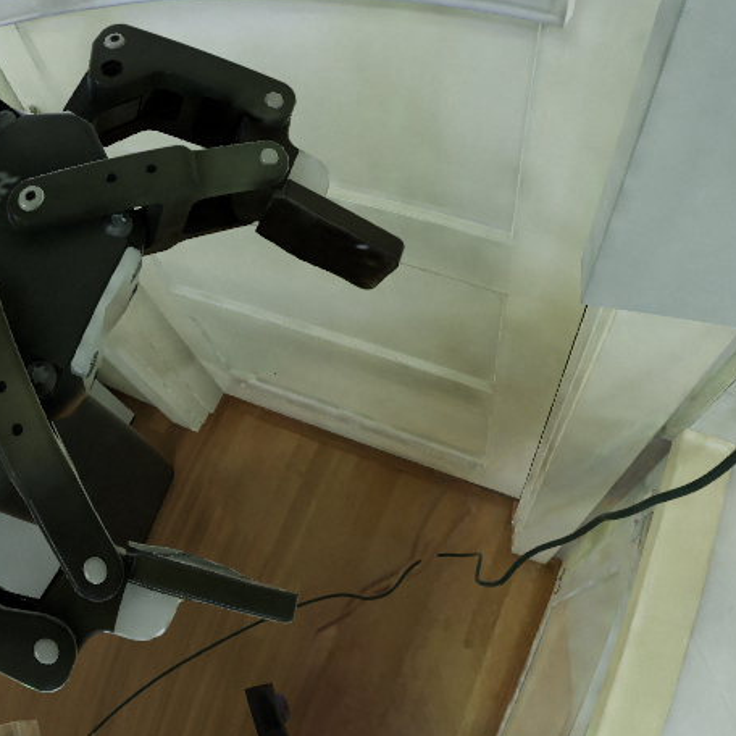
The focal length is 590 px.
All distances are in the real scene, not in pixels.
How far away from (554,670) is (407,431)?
2.125ft

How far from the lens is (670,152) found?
120 millimetres

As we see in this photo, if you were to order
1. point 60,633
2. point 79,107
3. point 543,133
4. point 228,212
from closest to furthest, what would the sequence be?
point 60,633 → point 79,107 → point 228,212 → point 543,133

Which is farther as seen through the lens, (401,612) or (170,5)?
(401,612)

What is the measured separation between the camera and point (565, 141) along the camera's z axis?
1.524 feet

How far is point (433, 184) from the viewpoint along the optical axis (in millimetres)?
609

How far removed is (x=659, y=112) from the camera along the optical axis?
11.2 cm

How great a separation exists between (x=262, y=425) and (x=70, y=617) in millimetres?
1500

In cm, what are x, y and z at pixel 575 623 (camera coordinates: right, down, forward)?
(29.5, 37.6, 77.0)

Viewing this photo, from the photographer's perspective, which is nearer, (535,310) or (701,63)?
(701,63)

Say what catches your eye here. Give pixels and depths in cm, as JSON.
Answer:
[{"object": "black cord", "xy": [672, 494], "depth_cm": 40.1}]

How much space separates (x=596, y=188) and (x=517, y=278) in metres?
0.184

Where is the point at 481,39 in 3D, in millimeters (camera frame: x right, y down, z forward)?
(75, -270, 429)

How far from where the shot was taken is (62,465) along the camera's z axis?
0.104m

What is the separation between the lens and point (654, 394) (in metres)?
0.483

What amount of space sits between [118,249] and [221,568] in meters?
0.073

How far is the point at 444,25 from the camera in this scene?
0.432m

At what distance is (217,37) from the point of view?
21.40 inches
